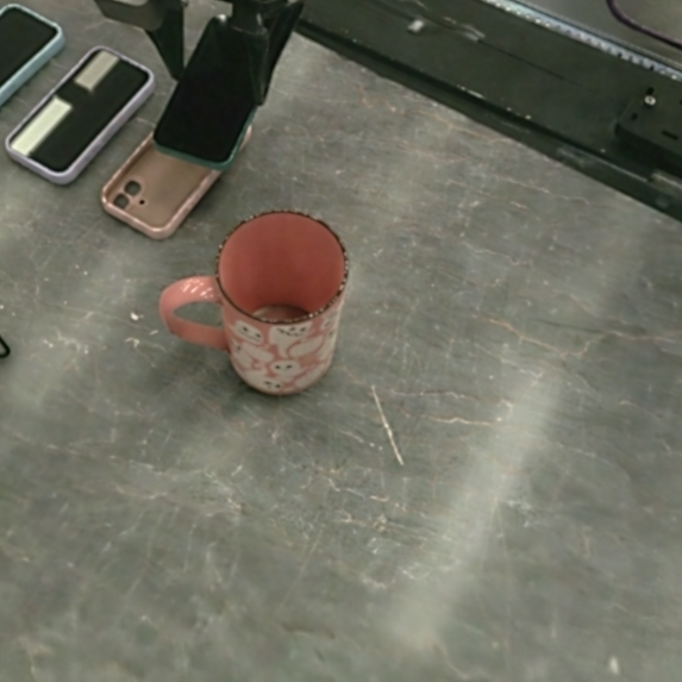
Check whether the spot at pixel column 490, row 415 lies at a greater depth than the purple phone case at column 135, row 102.
No.
Taking depth into account, what's the distance between the purple phone case at column 135, row 102 and the black phone at column 204, row 107 in cm? Reply in plain English.
The black phone at column 204, row 107 lies at a distance from the purple phone case at column 135, row 102 of about 11.9 centimeters.
how far is it the spot at pixel column 139, row 346 to the pink patterned mug at column 281, row 266
[cm] Reply in plain English.
The spot at pixel column 139, row 346 and the pink patterned mug at column 281, row 266 sit about 13.9 centimeters from each other.
I want to know how far the pink phone case at column 185, row 186 is from the spot at pixel column 204, row 575. [cm] Reply in plain English.
Going straight from the pink phone case at column 185, row 186 to the spot at pixel column 204, row 575 covers 35.3 centimeters.
What's the range from the camera to the pink patterned mug at column 281, row 266 in cm? Reply in plain English.
Relative to the camera, the pink patterned mug at column 281, row 266 sits at a depth of 47.3 centimeters.
